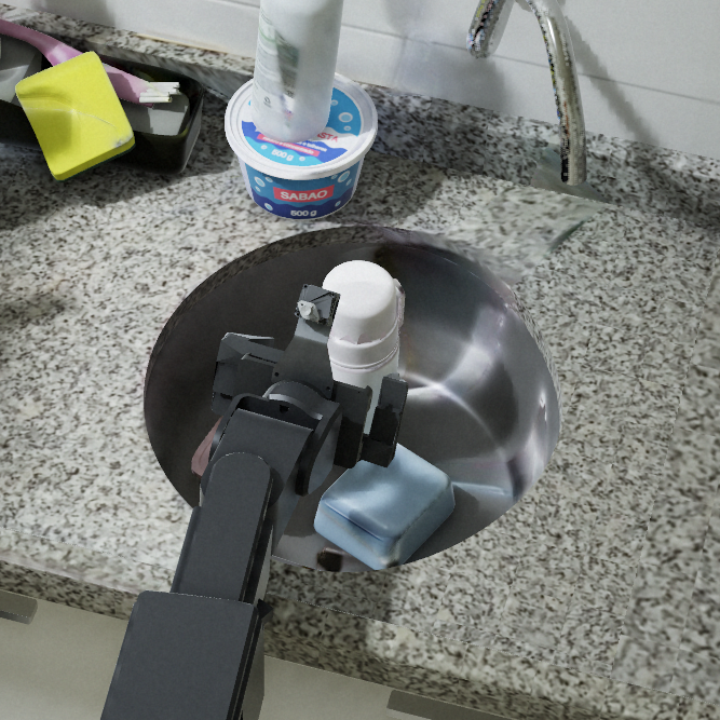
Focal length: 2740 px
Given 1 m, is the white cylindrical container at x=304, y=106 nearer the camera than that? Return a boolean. false
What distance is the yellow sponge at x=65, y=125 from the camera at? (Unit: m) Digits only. 2.20
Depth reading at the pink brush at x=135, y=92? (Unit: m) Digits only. 2.26
